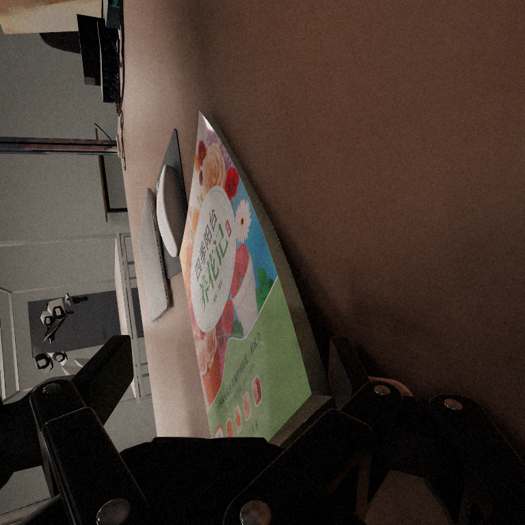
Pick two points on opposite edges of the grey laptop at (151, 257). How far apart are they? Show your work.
Real size ~ 21.5 cm
Endpoints: (143, 204), (160, 315)
Size in pixels = sqrt((160 - 143)**2 + (315 - 204)**2) = 112 px
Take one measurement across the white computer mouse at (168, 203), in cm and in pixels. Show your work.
Real size ~ 10.6 cm
Endpoints: (163, 166), (176, 256)
Size in pixels = sqrt((176 - 163)**2 + (256 - 166)**2) = 91 px
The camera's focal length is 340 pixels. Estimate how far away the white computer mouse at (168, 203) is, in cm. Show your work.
Depth = focal length * real size / size in pixels = 340 * 10.6 / 91 = 39.6 cm
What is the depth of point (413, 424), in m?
0.098
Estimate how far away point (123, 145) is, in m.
1.077
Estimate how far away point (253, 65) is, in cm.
20.7
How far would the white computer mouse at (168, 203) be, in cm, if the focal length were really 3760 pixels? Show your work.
Depth = focal length * real size / size in pixels = 3760 * 10.6 / 91 = 438.0 cm
